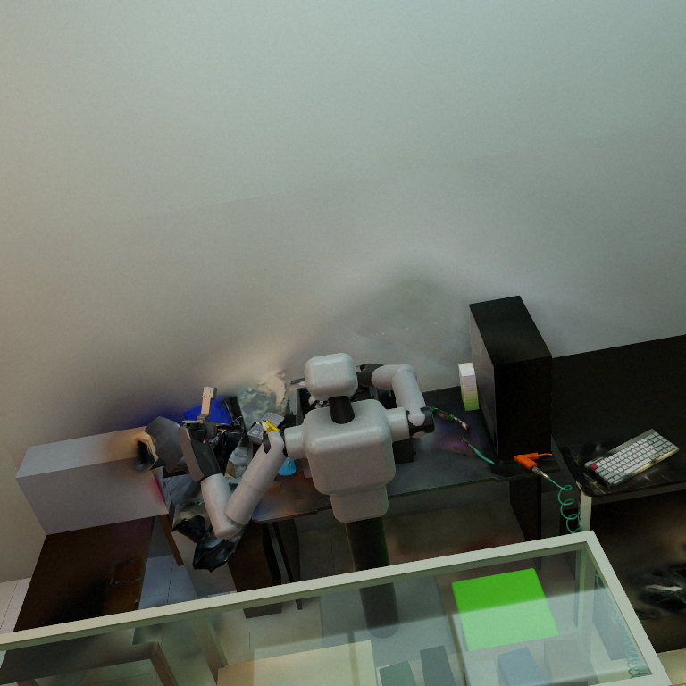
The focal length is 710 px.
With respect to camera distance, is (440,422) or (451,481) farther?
(440,422)

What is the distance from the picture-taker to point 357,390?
274.5cm

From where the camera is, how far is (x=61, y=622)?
2.676 metres

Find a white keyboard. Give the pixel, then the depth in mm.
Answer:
(660,447), 2490 mm

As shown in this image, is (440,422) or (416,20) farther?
(440,422)

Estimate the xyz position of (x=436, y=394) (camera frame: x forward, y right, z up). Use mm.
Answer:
(3064, 403, -222)

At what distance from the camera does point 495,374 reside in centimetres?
244.8

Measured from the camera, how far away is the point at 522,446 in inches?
103.79

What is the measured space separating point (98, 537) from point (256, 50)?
206.1 cm

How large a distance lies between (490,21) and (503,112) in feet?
0.988

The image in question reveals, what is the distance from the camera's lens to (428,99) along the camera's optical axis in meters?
2.433

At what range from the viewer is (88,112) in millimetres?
2355

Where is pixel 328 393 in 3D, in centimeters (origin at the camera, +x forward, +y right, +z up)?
(207.4, -4.3, -14.8)

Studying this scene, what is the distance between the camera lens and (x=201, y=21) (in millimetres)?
2241

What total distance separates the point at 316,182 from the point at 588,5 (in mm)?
1066

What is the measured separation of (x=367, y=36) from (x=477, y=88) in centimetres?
41.9

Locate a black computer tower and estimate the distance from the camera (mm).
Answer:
(521,358), 2438 mm

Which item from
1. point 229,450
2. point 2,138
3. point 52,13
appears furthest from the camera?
point 229,450

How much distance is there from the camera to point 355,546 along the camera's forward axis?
2.394 meters
